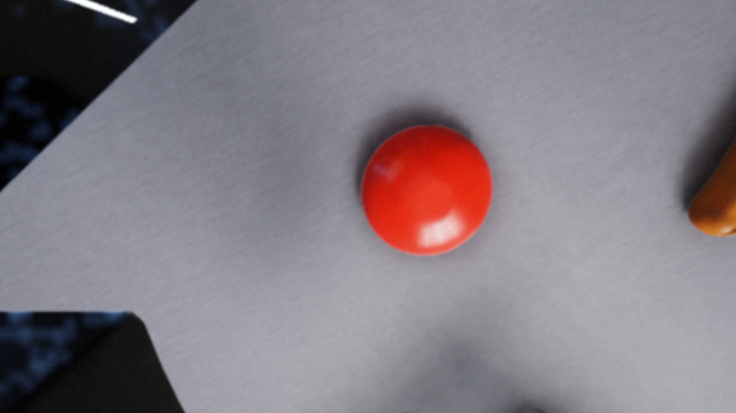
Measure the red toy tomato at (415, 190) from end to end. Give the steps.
Actual span ≈ 5.2 cm
Edges: (361, 190), (492, 190)
Apparent span = 492 - 361 = 131 px
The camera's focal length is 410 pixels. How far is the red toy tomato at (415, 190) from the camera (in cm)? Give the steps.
Depth = focal length * actual span / apparent span = 410 * 5.2 / 131 = 16.3 cm
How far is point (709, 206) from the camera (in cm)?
17.0
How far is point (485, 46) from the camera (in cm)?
15.6
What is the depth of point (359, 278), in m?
0.180
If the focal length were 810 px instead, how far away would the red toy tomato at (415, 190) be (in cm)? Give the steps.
Depth = focal length * actual span / apparent span = 810 * 5.2 / 131 = 32.2 cm
